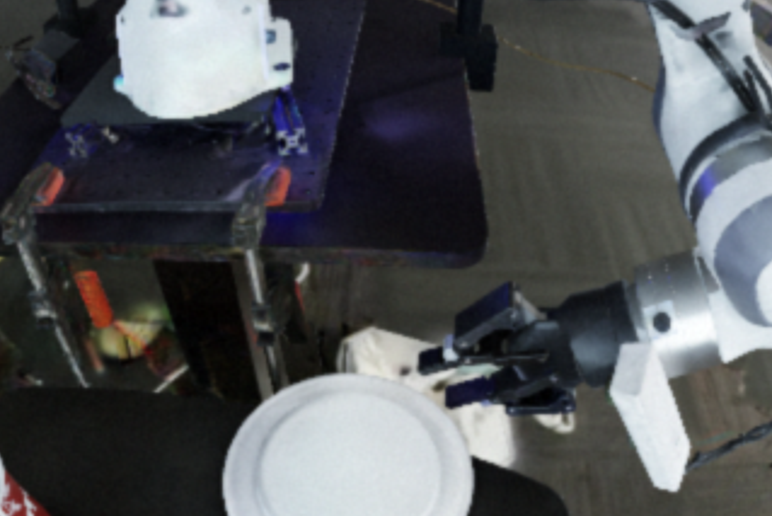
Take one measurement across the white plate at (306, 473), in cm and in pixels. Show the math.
Actual size ≈ 19.3 cm
Edge pixels: (223, 482), (474, 482)
Size in pixels = 474 - 223 = 251 px
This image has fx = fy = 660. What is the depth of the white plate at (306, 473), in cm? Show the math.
Depth = focal length × actual size / size in pixels = 660 × 19.3 / 251 = 50.7 cm
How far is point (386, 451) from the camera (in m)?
0.497
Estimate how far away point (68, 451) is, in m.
0.492
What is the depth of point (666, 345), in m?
0.428
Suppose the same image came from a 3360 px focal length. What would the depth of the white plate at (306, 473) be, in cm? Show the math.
Depth = focal length × actual size / size in pixels = 3360 × 19.3 / 251 = 258.4 cm
